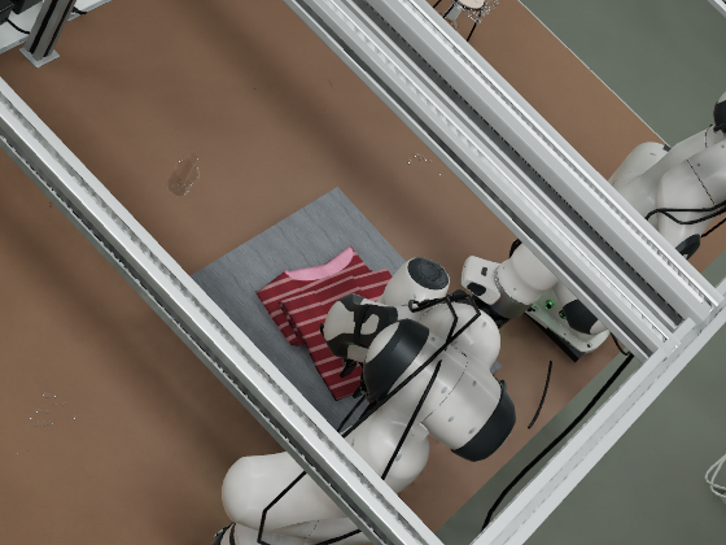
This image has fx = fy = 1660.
Input: Straight-line distance, the beige disc @ (475, 0) to point (405, 437), in feet?
Output: 5.6
Input: Find the real distance, not the image one, between point (620, 147) and point (412, 360). Answer in feet.
Output: 5.8
Input: does the camera sit more than 7 ft from the beige disc @ (475, 0)
Output: yes
Input: I'd like the distance from the camera to point (412, 360). Answer in feet.
Output: 7.0
Input: So how far away from us is point (476, 139) in this picture, in feet?
Output: 5.3
Input: What's the depth of point (620, 147) in this frame, in feet?
Output: 12.3
Input: how much farther is point (405, 437) compared to point (376, 70)
Answer in feet.
Output: 1.7
Input: How far away does point (47, 283) sit from the point where this was shot, in feet?
Output: 9.3
